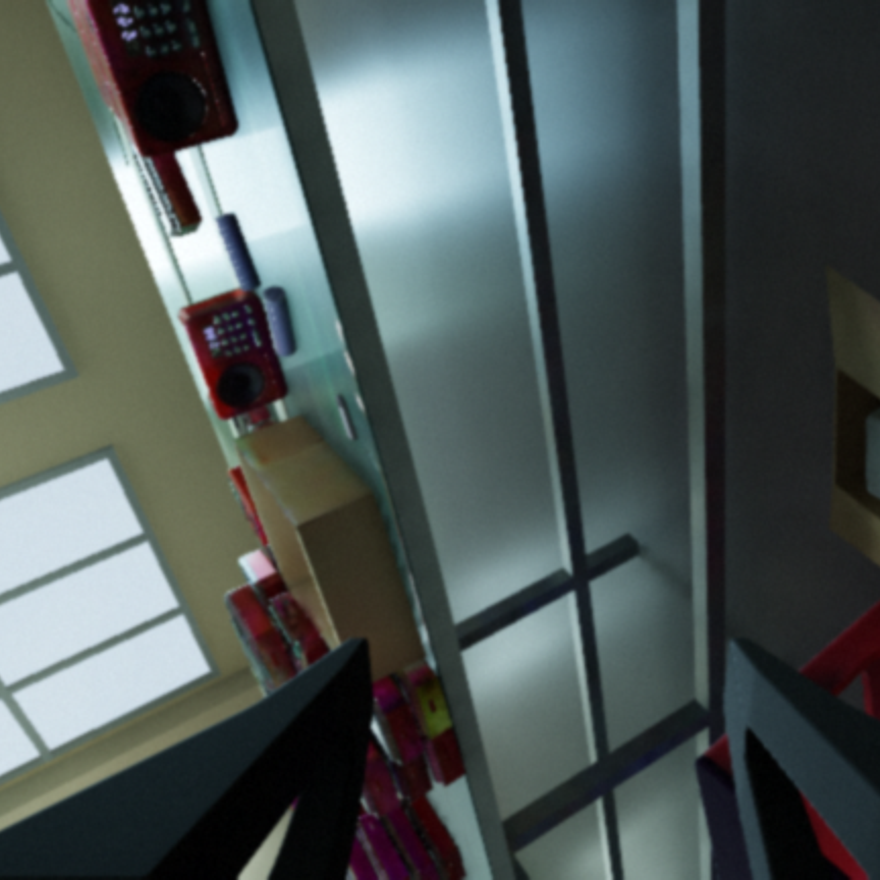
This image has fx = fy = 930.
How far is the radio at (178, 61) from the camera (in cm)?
59.3
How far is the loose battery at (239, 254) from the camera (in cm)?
76.7
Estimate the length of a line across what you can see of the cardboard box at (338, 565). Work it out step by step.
True size ≈ 26.2 cm
Edge pixels: (285, 419), (379, 678)
Apparent size = √((379 − 285)² + (678 − 419)²) = 276 px
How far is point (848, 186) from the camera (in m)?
1.18
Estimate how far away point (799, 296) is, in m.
1.34
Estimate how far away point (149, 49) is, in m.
0.59
